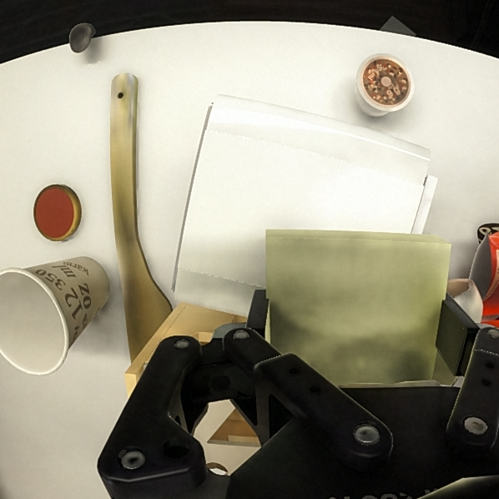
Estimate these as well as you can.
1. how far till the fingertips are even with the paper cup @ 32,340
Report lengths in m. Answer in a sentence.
In the pointing direction, the distance still to close between the jaws and the paper cup @ 32,340 is 0.076 m.
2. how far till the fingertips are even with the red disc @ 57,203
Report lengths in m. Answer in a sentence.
In the pointing direction, the distance still to close between the jaws and the red disc @ 57,203 is 0.153 m.
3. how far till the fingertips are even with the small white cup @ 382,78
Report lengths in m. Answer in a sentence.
In the pointing direction, the distance still to close between the jaws and the small white cup @ 382,78 is 0.128 m.
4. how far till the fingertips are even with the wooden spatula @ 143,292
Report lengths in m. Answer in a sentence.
In the pointing direction, the distance still to close between the jaws and the wooden spatula @ 143,292 is 0.147 m.
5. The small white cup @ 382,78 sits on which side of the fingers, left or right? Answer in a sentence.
To reach the small white cup @ 382,78, the hand has to go right.
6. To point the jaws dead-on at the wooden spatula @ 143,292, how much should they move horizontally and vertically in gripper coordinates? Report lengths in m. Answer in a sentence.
The in-plane displacement from the gripper axis to the wooden spatula @ 143,292 amounts to 0.167 m to the left and 0.060 m down.
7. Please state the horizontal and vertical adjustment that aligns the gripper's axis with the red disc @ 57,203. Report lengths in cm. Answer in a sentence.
The in-plane displacement from the gripper axis to the red disc @ 57,203 amounts to 25.2 cm to the left and 3.1 cm up.
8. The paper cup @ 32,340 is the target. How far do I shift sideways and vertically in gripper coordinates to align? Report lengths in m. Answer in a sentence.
The in-plane displacement from the gripper axis to the paper cup @ 32,340 amounts to 0.257 m to the left and 0.075 m down.
